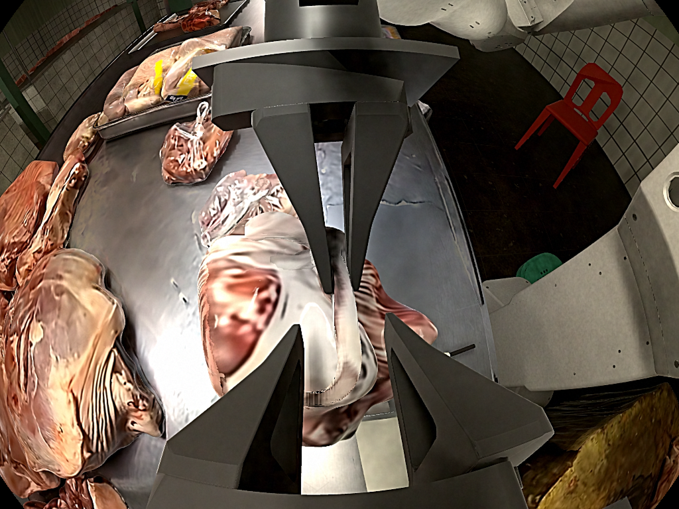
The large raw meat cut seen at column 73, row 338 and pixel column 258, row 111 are 32.8cm apart.
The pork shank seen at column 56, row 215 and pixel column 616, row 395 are 136.2cm apart.
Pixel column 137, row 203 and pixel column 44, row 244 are 23.6cm apart.
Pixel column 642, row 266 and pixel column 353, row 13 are 33.3cm apart.
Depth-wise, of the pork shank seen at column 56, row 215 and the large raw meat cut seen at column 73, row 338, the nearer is the large raw meat cut.
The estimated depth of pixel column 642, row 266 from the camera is 16.3cm.
